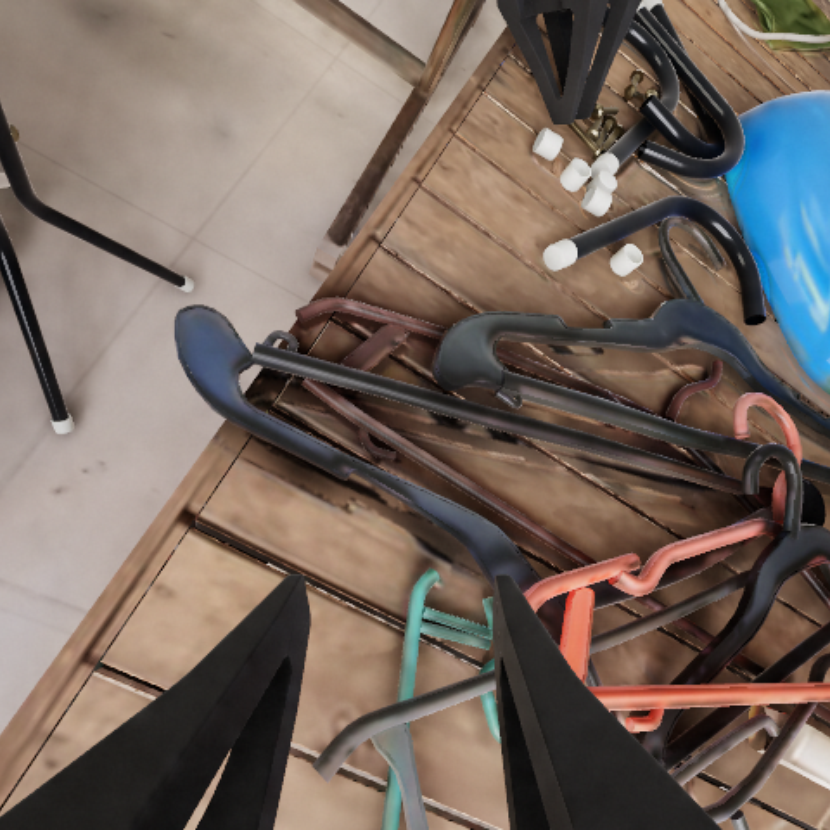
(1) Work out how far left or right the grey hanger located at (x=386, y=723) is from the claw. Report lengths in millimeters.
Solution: Left by 9 millimetres
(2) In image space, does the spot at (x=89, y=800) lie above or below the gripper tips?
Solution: Below
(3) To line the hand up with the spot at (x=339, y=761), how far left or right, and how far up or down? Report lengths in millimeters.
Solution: Left by 22 millimetres; down by 82 millimetres
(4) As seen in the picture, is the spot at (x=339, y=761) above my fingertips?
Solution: No
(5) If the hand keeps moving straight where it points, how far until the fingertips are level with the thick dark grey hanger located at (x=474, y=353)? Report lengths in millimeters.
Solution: 138 millimetres
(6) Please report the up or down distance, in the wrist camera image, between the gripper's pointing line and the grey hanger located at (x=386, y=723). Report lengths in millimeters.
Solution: Down by 81 millimetres
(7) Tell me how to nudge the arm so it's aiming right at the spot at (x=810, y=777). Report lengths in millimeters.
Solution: Right by 181 millimetres; down by 184 millimetres
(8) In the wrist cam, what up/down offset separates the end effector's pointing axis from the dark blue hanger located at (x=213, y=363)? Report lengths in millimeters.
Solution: Up by 7 millimetres
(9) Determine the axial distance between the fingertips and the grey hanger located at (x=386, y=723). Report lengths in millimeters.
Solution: 20 millimetres
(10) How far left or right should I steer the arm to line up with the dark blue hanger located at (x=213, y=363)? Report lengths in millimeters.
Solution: Left by 75 millimetres
